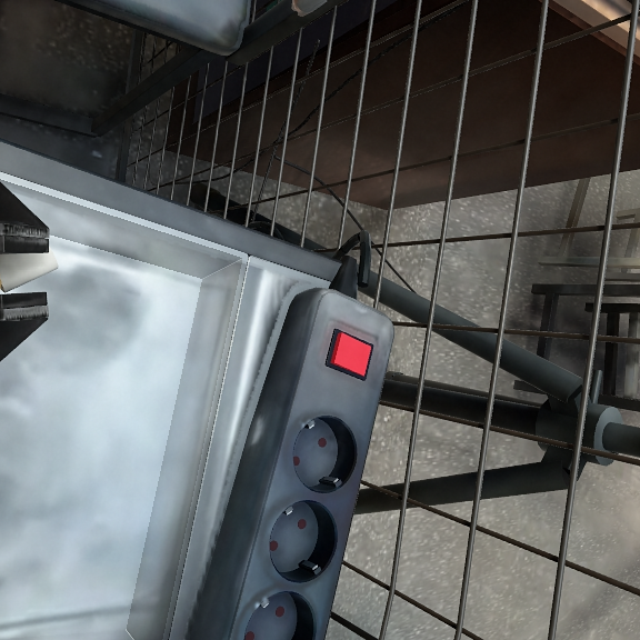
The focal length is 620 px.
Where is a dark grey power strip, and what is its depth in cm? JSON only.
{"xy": [298, 561], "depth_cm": 32.4}
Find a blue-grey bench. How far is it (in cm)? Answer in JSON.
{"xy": [172, 22], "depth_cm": 58.7}
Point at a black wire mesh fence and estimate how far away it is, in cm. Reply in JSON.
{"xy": [619, 140], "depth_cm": 31.5}
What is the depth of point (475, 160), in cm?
95.9
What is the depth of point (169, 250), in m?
0.310
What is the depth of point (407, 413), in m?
1.453
